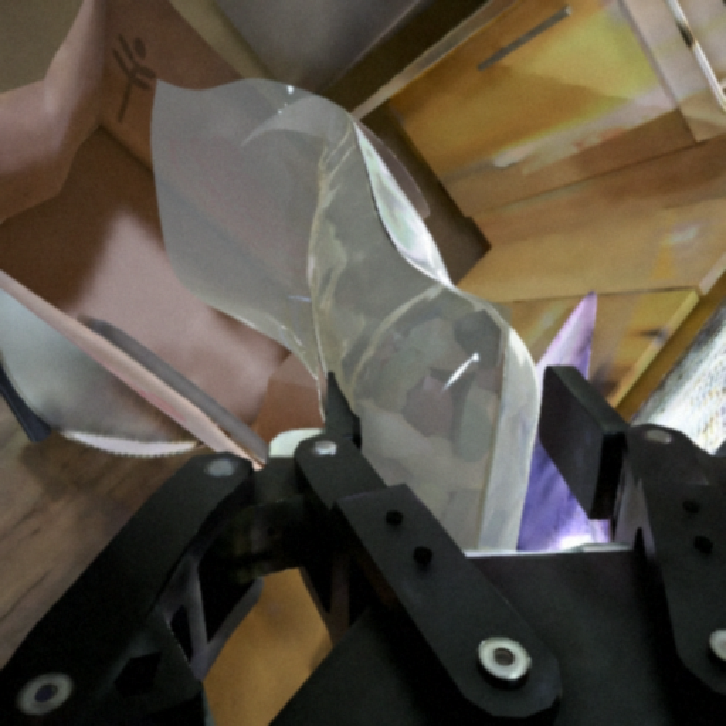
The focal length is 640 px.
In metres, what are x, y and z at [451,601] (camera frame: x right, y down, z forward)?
(0.010, 0.028, 0.075)

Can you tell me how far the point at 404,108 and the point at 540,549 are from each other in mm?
990

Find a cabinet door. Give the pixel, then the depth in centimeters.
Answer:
[599, 98], 95.7 centimeters

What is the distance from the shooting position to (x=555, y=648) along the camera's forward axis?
7.7 centimetres

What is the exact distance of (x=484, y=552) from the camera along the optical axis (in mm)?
95

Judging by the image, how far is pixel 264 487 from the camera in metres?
0.115

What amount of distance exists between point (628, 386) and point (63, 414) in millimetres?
631

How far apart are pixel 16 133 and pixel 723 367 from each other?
2.205 feet

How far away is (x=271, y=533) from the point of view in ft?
0.366

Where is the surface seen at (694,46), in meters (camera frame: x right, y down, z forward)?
(0.394, -0.377, 0.767)

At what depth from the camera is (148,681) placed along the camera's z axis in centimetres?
7.6

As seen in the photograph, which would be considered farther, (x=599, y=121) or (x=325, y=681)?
(x=599, y=121)

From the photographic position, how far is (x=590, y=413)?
0.445ft

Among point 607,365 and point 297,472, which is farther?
point 607,365

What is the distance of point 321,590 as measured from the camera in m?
0.111

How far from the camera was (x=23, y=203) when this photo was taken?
19.10 inches

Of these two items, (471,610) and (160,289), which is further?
(160,289)

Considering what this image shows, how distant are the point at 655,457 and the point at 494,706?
68 millimetres
